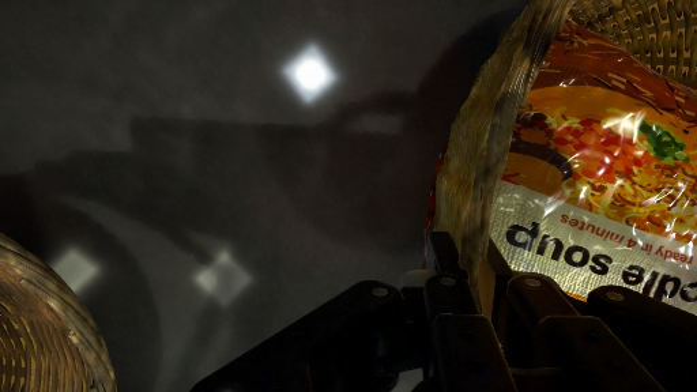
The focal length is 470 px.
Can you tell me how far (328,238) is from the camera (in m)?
0.242

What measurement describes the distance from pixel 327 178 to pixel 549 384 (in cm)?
15.9

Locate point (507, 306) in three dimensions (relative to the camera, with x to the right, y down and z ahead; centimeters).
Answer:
(4.2, 3.0, 12.4)

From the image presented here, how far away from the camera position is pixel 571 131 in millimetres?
179

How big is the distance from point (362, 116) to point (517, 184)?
8.6 centimetres

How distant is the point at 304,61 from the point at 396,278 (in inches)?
5.30

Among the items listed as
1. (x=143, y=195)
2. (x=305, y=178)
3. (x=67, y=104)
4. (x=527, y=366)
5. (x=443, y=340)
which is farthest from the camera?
(x=305, y=178)

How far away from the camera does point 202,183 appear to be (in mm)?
202

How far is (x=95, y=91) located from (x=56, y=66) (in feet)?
0.048

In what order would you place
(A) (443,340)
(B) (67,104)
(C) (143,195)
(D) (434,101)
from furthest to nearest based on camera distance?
(D) (434,101) > (C) (143,195) > (B) (67,104) > (A) (443,340)

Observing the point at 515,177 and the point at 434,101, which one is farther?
the point at 434,101

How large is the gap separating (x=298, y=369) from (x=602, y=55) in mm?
172

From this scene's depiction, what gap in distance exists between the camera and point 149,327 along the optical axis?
20.6 centimetres

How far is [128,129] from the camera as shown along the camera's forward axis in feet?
0.597

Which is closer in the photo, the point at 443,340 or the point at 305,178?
the point at 443,340

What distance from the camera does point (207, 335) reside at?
22.2cm

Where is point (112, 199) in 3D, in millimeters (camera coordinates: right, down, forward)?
(-94, 1, 186)

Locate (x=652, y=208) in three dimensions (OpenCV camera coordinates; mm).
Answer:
(116, 5, 177)

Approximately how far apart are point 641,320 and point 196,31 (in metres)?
0.177

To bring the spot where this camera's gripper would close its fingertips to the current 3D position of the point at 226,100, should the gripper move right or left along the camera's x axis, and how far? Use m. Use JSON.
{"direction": "left", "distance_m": 0.090}

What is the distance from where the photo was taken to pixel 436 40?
24.4cm

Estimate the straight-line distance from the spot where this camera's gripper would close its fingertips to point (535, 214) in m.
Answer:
0.038

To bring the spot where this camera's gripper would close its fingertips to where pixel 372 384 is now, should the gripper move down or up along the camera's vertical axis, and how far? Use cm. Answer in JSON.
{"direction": "down", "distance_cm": 2.6}

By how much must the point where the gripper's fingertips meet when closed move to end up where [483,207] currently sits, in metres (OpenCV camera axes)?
(-0.001, -0.018, -0.037)

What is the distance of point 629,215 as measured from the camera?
0.177 metres

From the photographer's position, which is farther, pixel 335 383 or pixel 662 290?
pixel 662 290

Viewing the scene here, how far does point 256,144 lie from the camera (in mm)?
210
